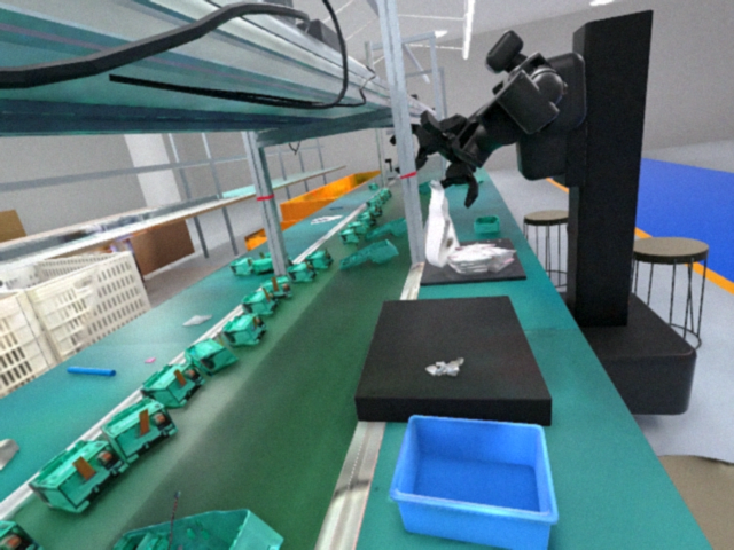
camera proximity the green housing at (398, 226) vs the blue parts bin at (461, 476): blue parts bin
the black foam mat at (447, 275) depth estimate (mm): 985
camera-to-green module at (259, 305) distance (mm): 953
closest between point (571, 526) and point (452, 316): point (571, 526)
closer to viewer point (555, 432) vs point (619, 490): point (619, 490)
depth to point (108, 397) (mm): 707
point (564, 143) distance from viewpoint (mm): 1270
